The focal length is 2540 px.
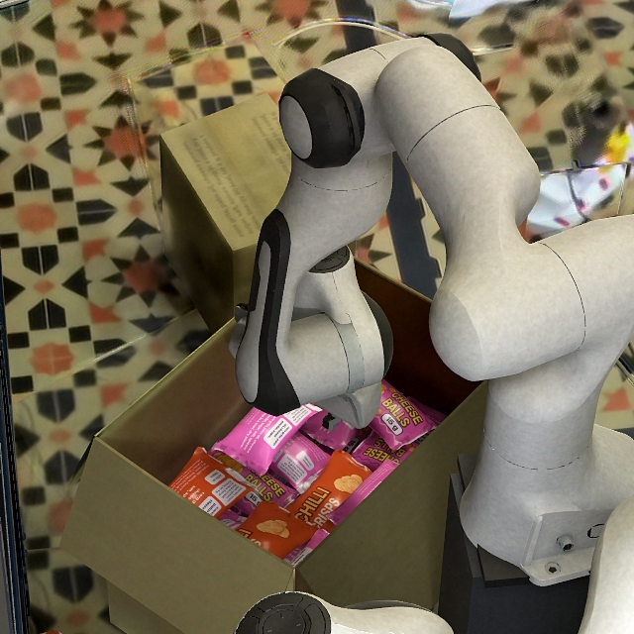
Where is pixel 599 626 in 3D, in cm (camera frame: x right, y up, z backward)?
(20.1, -22.0, -180.1)

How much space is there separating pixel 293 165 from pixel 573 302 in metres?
0.48

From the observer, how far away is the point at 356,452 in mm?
3242

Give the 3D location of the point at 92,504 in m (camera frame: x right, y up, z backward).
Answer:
(-0.267, -0.223, -3.020)

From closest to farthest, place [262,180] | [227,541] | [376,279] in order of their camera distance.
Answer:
[227,541] → [376,279] → [262,180]

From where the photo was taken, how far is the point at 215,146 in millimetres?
3530

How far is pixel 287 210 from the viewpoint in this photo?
2764 mm

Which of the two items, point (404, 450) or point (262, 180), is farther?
point (262, 180)

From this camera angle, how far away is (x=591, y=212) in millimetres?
3772

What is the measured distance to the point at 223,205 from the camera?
3.45 metres

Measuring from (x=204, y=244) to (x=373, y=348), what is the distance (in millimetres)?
675

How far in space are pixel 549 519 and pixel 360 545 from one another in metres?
0.41

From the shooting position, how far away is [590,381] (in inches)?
97.08

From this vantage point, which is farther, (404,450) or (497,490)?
(404,450)

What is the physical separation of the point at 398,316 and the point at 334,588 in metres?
0.46

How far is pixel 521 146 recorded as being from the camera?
97.26 inches

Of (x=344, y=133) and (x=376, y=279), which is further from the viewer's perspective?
(x=376, y=279)

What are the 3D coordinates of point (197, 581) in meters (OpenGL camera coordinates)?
(-0.139, -0.307, -2.951)

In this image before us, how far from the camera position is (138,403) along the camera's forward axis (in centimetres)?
304.4

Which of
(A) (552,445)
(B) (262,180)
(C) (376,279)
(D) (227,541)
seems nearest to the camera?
(A) (552,445)

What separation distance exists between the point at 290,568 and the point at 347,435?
1.320ft

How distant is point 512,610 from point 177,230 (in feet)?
3.62

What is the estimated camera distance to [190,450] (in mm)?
3219
